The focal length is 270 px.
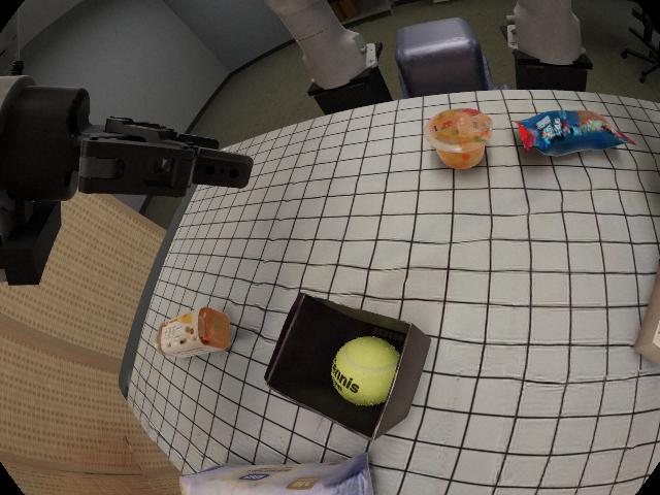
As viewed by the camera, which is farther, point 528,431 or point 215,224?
point 215,224

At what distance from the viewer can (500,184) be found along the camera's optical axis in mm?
289

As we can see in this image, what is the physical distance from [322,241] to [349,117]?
0.278 metres

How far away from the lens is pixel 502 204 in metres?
0.275

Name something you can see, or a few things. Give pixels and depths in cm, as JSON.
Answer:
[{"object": "black box", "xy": [311, 344], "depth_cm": 24.4}, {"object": "drink bottle", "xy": [191, 340], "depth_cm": 34.1}, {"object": "orange fruit jelly cup", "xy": [462, 128], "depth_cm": 28.8}, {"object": "blue snack bag", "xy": [586, 126], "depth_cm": 20.6}, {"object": "yellow tennis ball", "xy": [360, 370], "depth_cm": 21.0}]

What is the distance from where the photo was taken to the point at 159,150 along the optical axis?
0.338ft

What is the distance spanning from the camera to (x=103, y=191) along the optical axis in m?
0.093

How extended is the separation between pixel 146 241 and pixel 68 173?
3.253ft

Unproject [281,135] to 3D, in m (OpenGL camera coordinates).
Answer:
(-0.113, 0.259, -0.584)

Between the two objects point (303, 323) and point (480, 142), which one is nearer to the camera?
point (303, 323)

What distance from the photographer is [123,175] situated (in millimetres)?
97

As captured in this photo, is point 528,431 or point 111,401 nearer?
point 528,431

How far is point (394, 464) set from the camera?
20.9cm

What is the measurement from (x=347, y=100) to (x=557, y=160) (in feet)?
1.609

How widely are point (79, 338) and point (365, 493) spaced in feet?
3.256

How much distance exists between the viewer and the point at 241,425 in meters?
0.307

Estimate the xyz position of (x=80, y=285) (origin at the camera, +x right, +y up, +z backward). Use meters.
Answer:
(-0.855, -0.129, -0.646)

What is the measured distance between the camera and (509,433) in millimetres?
173
